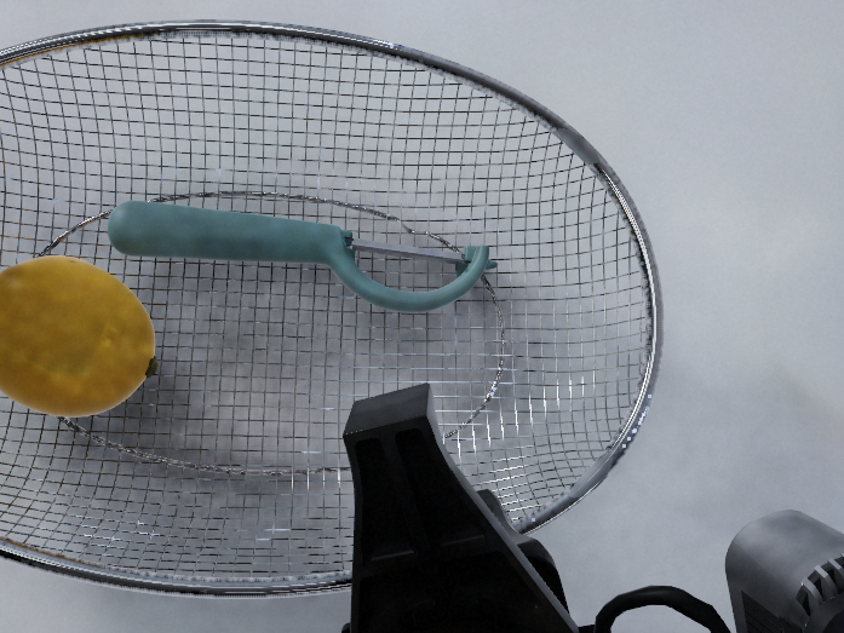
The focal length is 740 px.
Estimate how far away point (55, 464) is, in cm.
31.5
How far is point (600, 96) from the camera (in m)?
0.385
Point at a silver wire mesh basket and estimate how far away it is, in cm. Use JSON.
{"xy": [653, 340], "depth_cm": 27.7}
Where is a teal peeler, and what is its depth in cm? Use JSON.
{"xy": [166, 224], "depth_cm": 30.5}
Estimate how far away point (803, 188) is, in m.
0.378
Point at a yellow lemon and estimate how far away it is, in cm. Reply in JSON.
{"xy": [95, 349], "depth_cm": 26.0}
